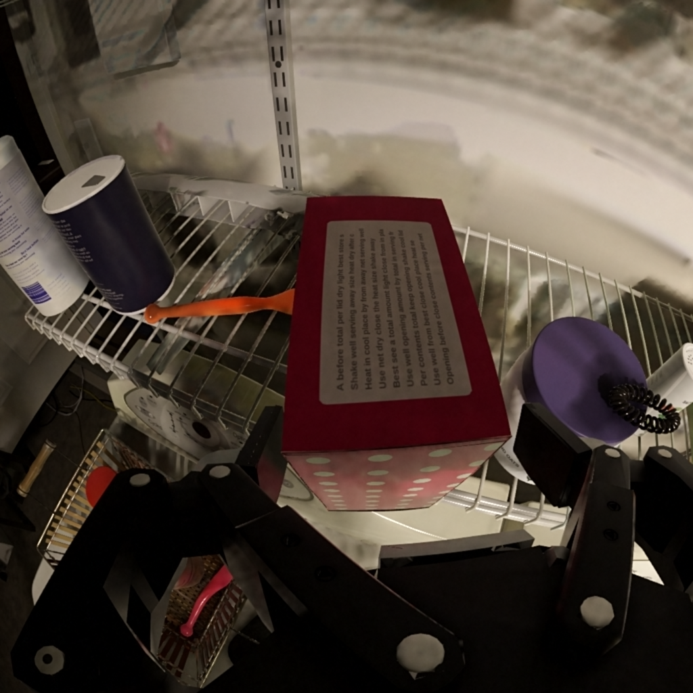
Which of the orange stick located at 195,310 and the pink stick located at 213,585 is the camera farther from?
Answer: the pink stick
Looking at this photo, is the pink box located at 362,345 or the wire basket located at 196,635 farther from where the picture was taken?
Answer: the wire basket
How far does the camera sit from the dark blue canister located at 89,220?
Answer: 212 mm
Depth estimate for pixel 120,383, please.
Answer: 495 mm
